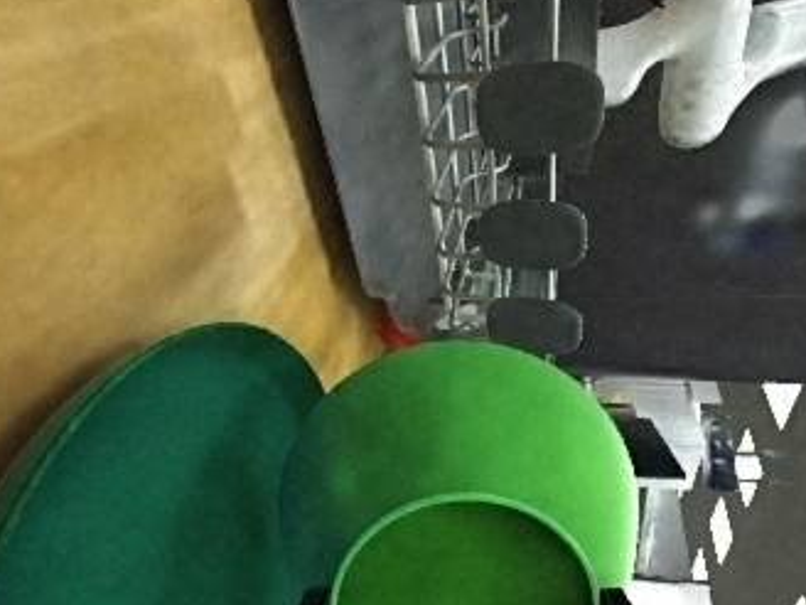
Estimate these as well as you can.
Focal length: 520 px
How do I get my jaws over to the grey dish rack at (387, 121)? Need all three directions. Roughly is fine.

It's 2 inches to the left, 8 inches up and 7 inches forward.

